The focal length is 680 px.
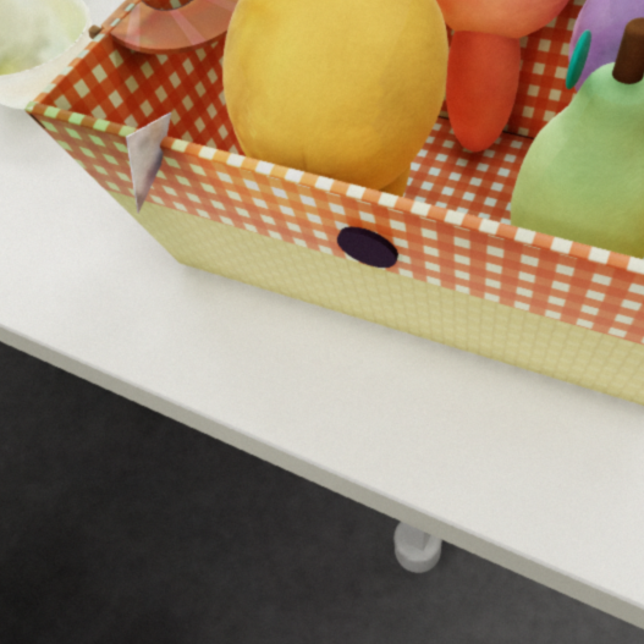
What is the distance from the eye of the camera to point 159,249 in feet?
1.12

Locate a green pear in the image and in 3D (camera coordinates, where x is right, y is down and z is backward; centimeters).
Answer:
[601, 165], at (9.7, -5.3, -23.5)

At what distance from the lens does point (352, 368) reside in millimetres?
291

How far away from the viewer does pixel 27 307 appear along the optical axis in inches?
13.02

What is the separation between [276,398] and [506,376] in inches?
3.80

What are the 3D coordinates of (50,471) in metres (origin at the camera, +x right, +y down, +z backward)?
(-0.452, 0.255, -1.147)

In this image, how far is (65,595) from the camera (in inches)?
40.40

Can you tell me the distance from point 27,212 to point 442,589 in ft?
2.68

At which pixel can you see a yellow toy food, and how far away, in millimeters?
(309, 88), 220 millimeters

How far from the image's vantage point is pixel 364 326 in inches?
11.90

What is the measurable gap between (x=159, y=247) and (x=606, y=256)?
0.22 m

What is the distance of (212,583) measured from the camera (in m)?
1.01

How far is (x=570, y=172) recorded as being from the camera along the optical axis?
9.49 inches

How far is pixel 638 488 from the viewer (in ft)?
0.81

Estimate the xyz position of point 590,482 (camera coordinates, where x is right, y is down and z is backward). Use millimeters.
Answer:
(102, 61, -251)
